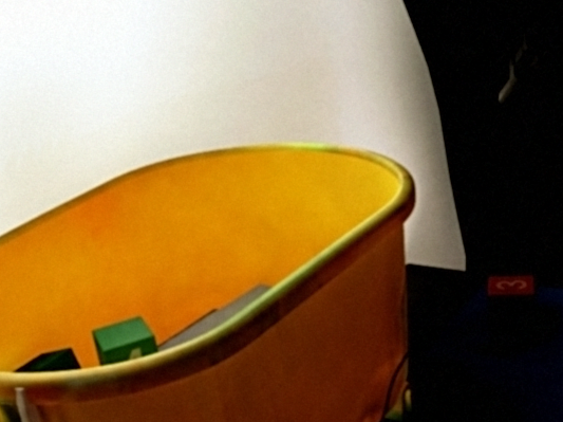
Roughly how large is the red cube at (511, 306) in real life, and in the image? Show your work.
True size ≈ 4.0 cm
Endpoints: (511, 276), (512, 334)
Size in the image = √((512 − 511)² + (334 − 276)²) = 58 px
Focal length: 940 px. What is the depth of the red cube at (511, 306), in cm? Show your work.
Depth = focal length × true size ÷ size in the image = 940 × 4.0 ÷ 58 = 64.8 cm
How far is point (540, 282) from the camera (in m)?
0.687
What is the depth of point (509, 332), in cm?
62.1
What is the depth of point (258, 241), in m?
0.637
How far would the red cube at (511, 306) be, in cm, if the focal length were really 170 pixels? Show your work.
Depth = focal length × true size ÷ size in the image = 170 × 4.0 ÷ 58 = 11.7 cm
